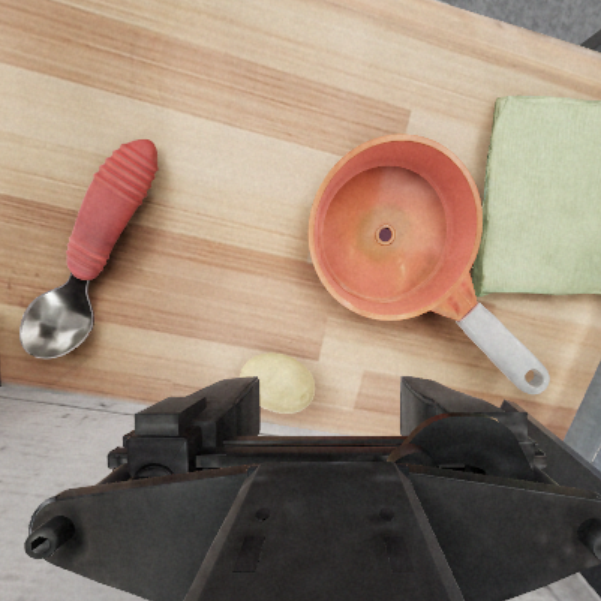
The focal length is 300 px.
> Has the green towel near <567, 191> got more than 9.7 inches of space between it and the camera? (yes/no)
No.
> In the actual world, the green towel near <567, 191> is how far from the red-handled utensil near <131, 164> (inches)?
~8.8 inches.
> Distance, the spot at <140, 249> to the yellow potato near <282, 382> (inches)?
~4.3 inches.
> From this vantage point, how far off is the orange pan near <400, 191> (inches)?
~6.6 inches.
